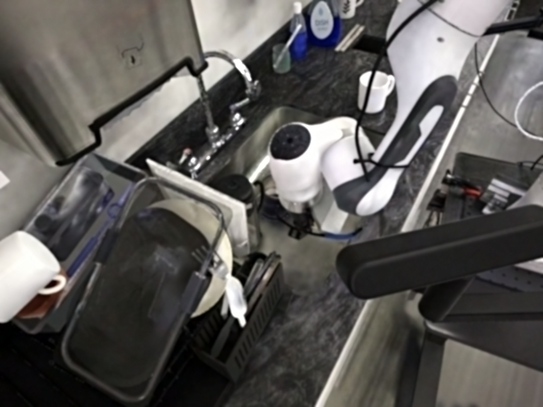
(1) In terms of distance to the camera, which is greater: the blue dish soap bottle @ x=325, y=34 or the white cup @ x=34, y=269?
Solution: the blue dish soap bottle
(2) Which is further off, the clear plastic bin lid @ x=158, y=292 or point x=317, y=105?
Solution: point x=317, y=105
(3) Tell me the distance from the camera to point x=412, y=314.
Solution: around 150.8 cm
(4) Depth reading at point x=332, y=189?
Solution: around 61.9 cm
(5) From where this photo was taken, how far away is point x=431, y=340?
Solution: around 134.0 cm
(6) Distance to point x=242, y=384 exceeds distance to point x=395, y=71 by how much?
Solution: around 15.0 cm
(7) What's the z-distance of point x=517, y=393 from the camera?
Solution: around 130.7 cm
